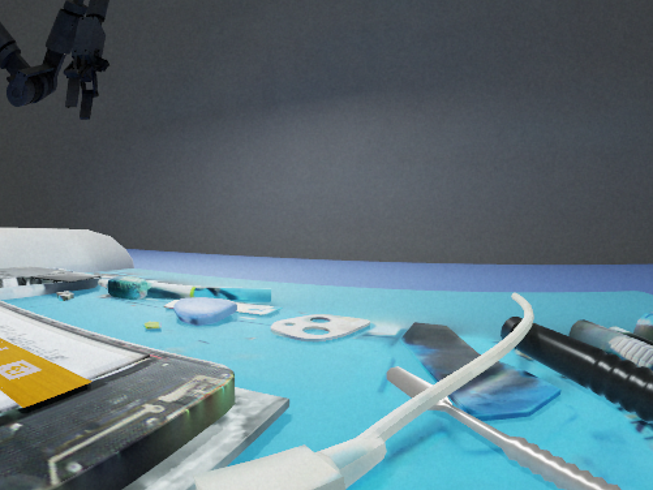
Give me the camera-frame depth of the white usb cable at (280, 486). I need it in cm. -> 4.2
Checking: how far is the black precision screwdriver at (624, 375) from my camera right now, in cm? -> 6.3
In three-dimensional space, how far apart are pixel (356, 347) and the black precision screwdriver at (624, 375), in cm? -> 8.8
